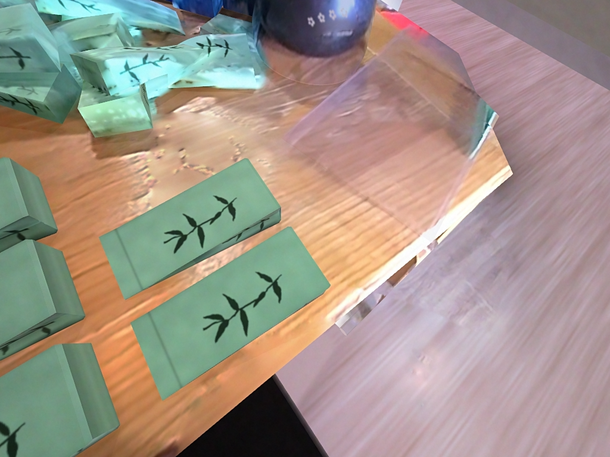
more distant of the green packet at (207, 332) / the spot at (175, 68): the spot at (175, 68)
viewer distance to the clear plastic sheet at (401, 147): 31 centimeters
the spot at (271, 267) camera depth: 20 centimeters
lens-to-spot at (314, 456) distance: 53 centimeters
